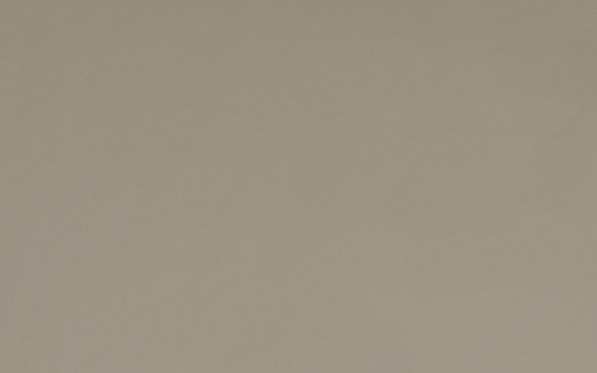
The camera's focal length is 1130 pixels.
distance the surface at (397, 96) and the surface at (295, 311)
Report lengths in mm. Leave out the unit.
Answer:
242
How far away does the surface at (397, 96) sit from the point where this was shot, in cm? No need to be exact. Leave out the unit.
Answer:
104
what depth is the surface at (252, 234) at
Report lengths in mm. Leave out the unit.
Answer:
979
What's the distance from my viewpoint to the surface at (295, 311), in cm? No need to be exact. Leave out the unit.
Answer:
92
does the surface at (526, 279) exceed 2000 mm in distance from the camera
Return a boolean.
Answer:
False
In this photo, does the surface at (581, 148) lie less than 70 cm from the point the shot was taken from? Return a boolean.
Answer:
False
